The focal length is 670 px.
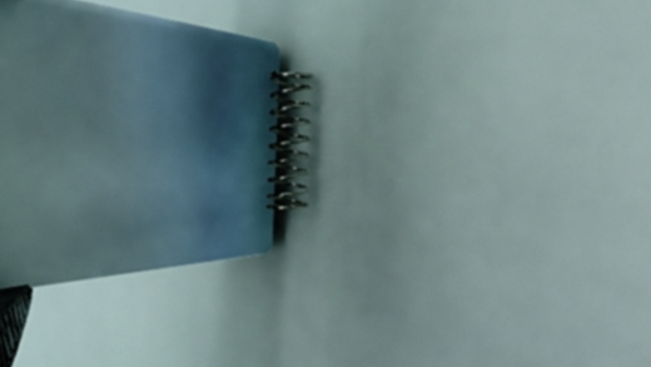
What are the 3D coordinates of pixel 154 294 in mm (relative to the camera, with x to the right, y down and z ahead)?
(-85, 55, 322)

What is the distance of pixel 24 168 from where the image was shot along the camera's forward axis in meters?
0.170

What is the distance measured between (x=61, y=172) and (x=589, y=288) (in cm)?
14.5

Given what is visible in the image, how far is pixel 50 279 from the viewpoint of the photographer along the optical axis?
7.02 inches

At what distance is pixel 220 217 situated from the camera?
231 mm

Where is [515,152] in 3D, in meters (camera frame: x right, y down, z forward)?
(0.053, -0.009, 0.199)

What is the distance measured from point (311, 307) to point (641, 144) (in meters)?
0.126

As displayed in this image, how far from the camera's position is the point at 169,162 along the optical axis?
0.691 ft

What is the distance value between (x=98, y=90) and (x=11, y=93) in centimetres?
2.7

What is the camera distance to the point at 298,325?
25.7 centimetres

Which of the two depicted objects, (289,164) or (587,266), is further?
(289,164)

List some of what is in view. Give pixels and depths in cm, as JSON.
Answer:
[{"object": "coil spring", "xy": [273, 179], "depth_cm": 24.2}]

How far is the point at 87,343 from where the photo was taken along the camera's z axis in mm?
370

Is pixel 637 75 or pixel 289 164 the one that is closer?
pixel 637 75

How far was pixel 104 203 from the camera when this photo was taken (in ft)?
0.627

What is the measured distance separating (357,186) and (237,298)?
81 mm

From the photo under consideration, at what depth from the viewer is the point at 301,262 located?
255 mm
